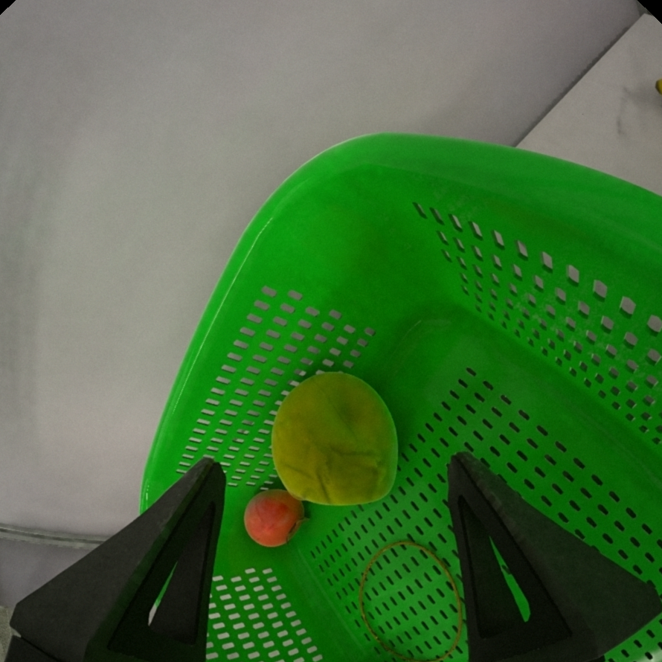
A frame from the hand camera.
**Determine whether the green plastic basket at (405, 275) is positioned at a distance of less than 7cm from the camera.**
No

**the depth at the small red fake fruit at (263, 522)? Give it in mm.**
165mm or so.

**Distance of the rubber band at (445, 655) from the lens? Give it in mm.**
About 95mm.

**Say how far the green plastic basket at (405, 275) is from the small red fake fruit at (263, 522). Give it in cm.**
I get 15.9cm.

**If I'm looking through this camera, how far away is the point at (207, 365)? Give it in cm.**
14.4cm.

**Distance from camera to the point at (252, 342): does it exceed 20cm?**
No

